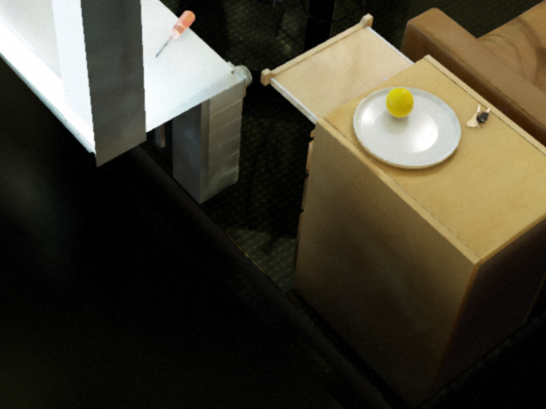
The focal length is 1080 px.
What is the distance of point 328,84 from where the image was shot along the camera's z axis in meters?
2.823

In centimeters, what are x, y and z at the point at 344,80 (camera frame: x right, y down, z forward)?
(18.9, -32.7, 283.7)

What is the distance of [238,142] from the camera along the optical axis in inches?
123.61

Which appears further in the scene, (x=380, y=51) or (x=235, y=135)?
(x=235, y=135)

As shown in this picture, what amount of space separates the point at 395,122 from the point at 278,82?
1.106 feet

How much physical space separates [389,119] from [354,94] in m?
0.150

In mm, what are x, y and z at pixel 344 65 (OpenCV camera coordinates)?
(191, -371, 2873)

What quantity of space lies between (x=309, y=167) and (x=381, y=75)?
308 millimetres

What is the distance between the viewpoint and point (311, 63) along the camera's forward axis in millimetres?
2869

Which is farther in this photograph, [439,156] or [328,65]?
[328,65]

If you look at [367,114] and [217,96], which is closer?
[367,114]

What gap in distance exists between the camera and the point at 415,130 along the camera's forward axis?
2.682 metres

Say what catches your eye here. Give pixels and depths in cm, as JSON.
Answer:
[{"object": "red screwdriver", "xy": [185, 18], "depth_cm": 277.6}, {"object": "keys", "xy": [470, 123], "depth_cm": 271.2}, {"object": "yellow fruit", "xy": [404, 98], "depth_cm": 265.9}]

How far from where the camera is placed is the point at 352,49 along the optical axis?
2.913 meters

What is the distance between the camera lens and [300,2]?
10.791 feet

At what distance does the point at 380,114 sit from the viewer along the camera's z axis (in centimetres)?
271.1

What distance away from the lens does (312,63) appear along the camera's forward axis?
9.414 feet

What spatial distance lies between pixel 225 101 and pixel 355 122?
1.444ft
